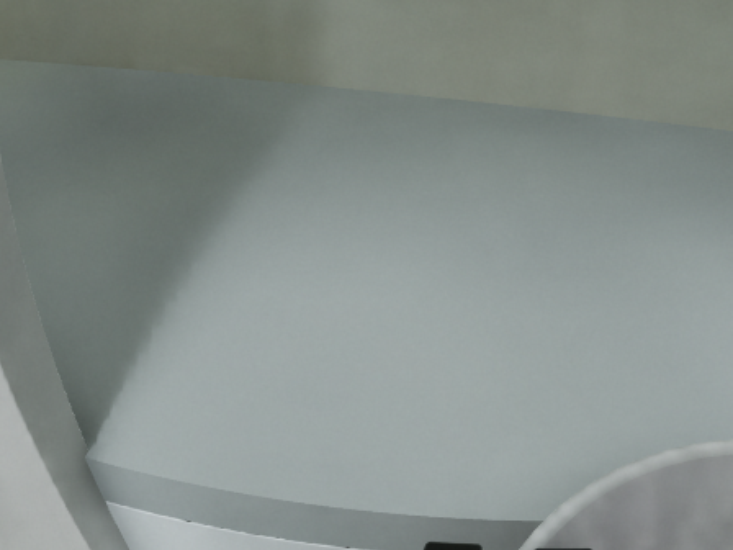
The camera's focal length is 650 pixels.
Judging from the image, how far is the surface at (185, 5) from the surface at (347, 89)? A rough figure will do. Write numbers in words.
Thirteen centimetres.
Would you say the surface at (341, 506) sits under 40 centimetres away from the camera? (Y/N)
Y.
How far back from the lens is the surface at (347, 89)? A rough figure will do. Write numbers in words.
Forty-two centimetres.
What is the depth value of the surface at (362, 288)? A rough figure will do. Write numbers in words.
Twenty-four centimetres.
